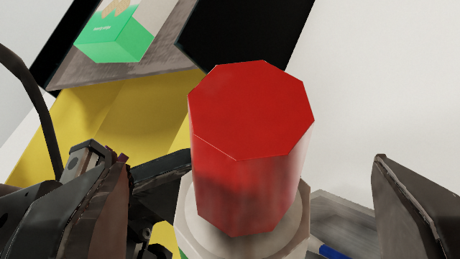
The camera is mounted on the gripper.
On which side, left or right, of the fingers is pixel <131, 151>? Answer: Left, judging by the image.
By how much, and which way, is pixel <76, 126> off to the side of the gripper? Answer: 13.5 cm to the left, approximately.
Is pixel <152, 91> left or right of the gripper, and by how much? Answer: Approximately 6.8 cm to the left.
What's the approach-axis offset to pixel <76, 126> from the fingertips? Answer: Pixel <76, 126> is 30.0 cm ahead.
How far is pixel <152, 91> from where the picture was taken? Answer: 46.4 cm from the camera.
